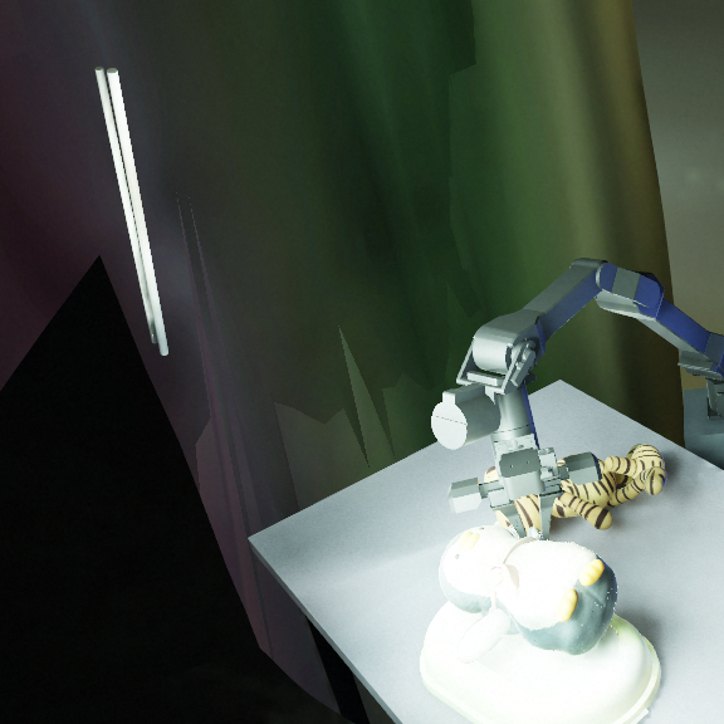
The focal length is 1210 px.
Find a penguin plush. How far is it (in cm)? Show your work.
Location: (509, 601)
Edge pixels: (446, 597), (616, 583)
Apparent size = sqrt((616 - 446)^2 + (597 - 583)^2) = 171 px
Actual size: about 20.5 cm
Depth = focal length * actual size / apparent size = 1210 * 20.5 / 171 = 145.1 cm
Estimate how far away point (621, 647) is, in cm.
138.0
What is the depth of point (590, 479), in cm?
144.6
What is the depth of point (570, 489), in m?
1.661
